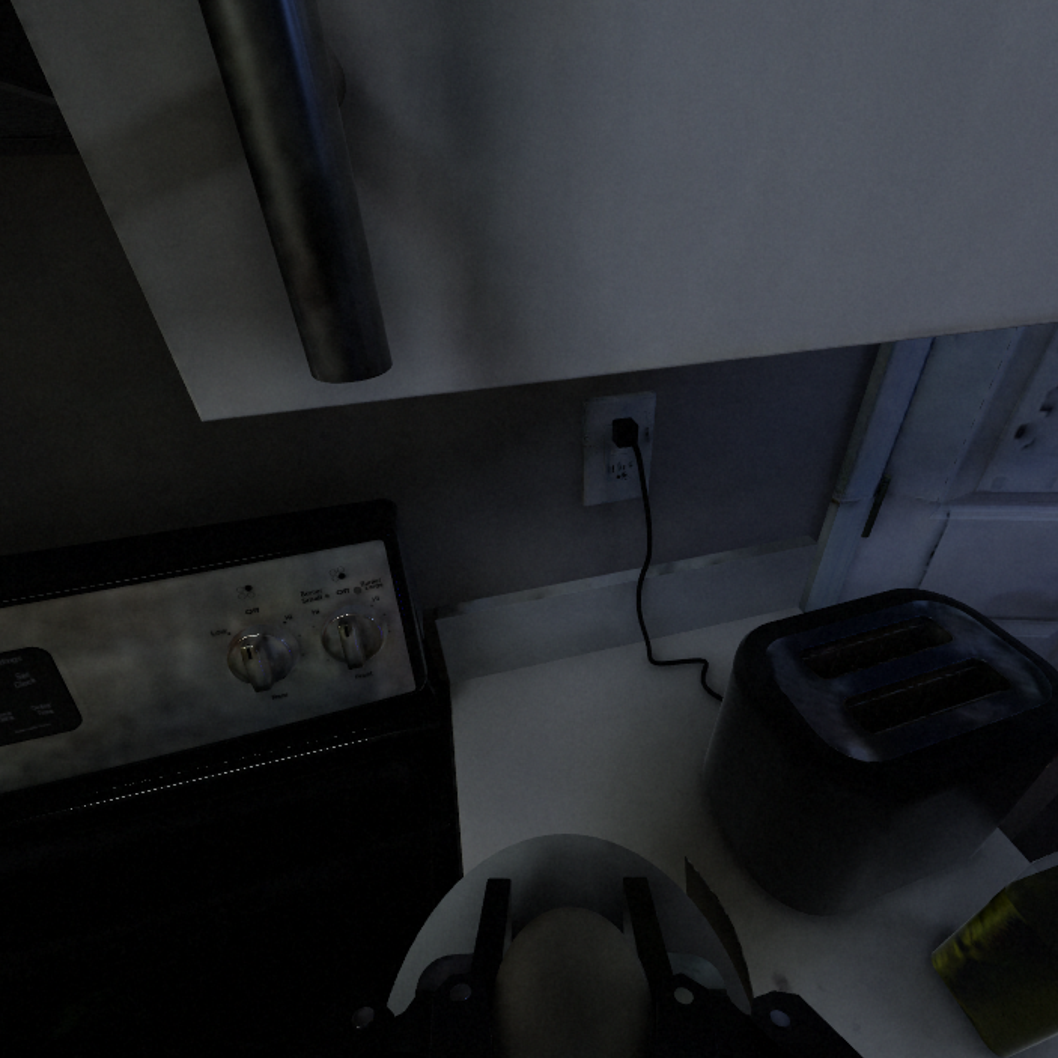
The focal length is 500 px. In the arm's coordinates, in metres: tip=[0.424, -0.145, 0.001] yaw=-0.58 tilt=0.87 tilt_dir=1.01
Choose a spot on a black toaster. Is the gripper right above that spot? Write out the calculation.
Black toaster: pixel (829, 804)
Spot straight below the gripper: (568, 926)
Offset right in the picture ~ 0.174 m
Offset up in the picture ~ 0.108 m
Picture right, in the arm's axes = (cos(yaw), sin(yaw)) = (cos(-0.58), sin(-0.58)) = (0.836, -0.548)
Picture up, in the arm's axes = (-sin(yaw), cos(yaw)) = (0.548, 0.836)
Move = offset right * picture right + offset up * picture up = 0.174 * (0.836, -0.548) + 0.108 * (0.548, 0.836) = (0.205, -0.005) m
New position = tip + move = (0.424, -0.145) + (0.205, -0.005) = (0.629, -0.150) m
Length of the move = sqrt(0.205**2 + (-0.005)**2) = 0.205 m
Lined up (within 0.02 m)? 0.205 >= 0.02, so no
